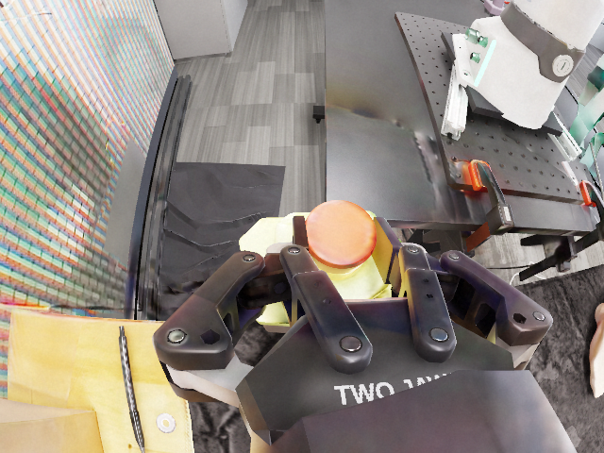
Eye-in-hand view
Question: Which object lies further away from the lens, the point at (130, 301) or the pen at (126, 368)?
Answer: The point at (130, 301).

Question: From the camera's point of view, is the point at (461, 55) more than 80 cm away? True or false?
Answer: False.

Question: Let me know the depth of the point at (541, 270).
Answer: Roughly 0.421 m.

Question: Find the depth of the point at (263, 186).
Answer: Roughly 1.369 m.

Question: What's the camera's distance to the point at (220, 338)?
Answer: Roughly 0.078 m.

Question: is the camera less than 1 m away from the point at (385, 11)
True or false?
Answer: True.

